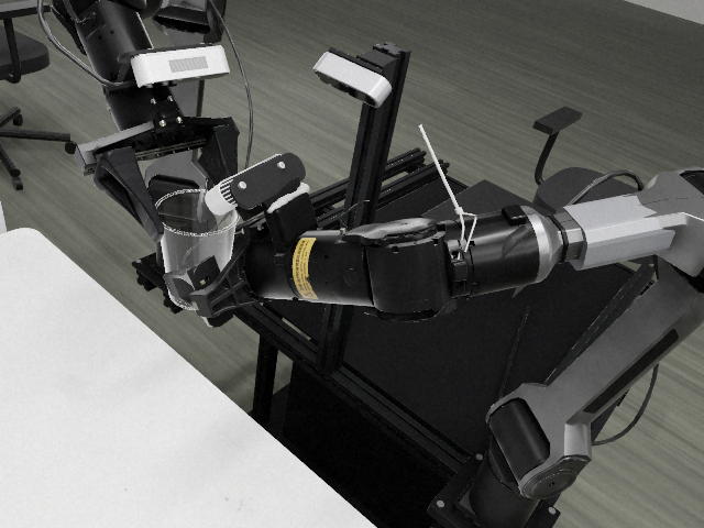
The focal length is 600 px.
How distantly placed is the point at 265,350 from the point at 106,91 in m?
0.800

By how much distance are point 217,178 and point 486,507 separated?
0.459 m

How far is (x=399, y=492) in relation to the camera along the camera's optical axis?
1.175 m

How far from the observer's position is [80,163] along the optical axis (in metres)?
0.487

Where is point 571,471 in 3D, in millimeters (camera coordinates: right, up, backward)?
(215, -203, -585)

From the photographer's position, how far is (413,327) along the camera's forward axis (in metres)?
1.021

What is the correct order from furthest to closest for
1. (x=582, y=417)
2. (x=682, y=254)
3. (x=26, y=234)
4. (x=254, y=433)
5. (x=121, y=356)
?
(x=26, y=234)
(x=121, y=356)
(x=254, y=433)
(x=582, y=417)
(x=682, y=254)

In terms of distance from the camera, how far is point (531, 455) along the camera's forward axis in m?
0.592

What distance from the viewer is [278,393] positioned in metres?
1.485

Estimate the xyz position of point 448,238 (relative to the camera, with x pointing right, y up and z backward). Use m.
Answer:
(0.065, 0.017, -0.403)

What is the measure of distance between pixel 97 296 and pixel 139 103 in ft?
1.713

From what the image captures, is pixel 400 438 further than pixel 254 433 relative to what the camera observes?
Yes

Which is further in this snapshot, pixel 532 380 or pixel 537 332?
pixel 537 332

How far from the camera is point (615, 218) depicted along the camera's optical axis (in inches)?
16.86

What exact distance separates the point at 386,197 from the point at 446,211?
16.6 cm

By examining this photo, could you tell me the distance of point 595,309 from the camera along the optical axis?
3.768ft

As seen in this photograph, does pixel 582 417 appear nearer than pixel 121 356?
Yes

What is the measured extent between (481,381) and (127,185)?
2.140 feet

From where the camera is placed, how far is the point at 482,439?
2.798ft

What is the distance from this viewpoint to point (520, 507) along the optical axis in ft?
2.108

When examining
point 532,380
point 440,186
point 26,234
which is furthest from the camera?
point 440,186

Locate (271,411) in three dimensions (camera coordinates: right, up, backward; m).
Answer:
(-0.194, -0.356, -1.436)

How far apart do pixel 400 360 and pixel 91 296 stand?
49.8cm
